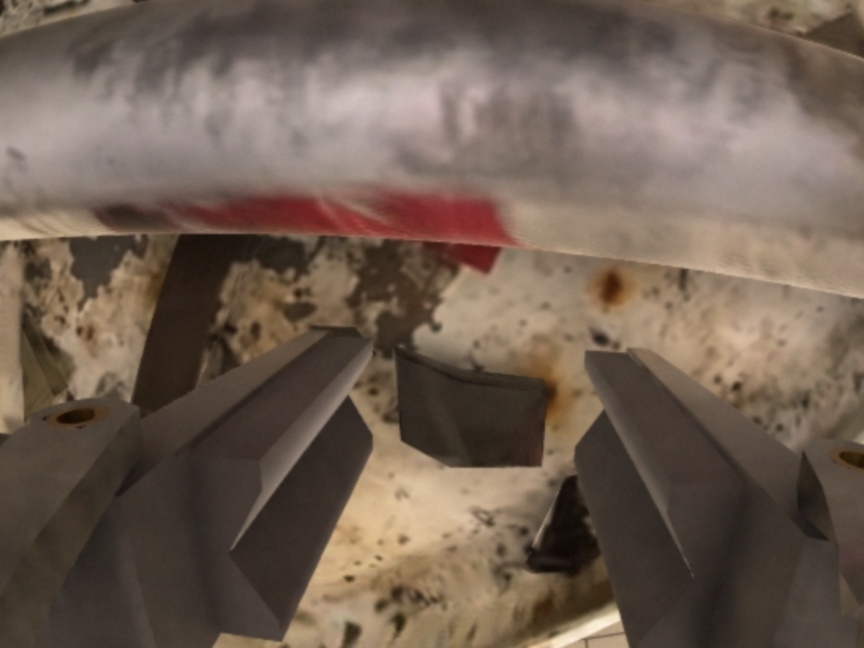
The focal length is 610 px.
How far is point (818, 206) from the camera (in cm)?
6.8
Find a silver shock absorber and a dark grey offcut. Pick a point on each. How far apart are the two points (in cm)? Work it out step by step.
Silver shock absorber: at (711, 135), depth ≈ 6.5 cm
Dark grey offcut: at (501, 422), depth ≈ 11.5 cm
Offset across the image ≈ 4.3 cm
Depth offset = 11.5 - 6.5 = 5.0 cm
Straight-line distance = sqrt(offset across the image^2 + depth offset^2) = sqrt(4.3^2 + 5.0^2) = 6.6 cm
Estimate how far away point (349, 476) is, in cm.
9.2
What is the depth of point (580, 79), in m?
0.06
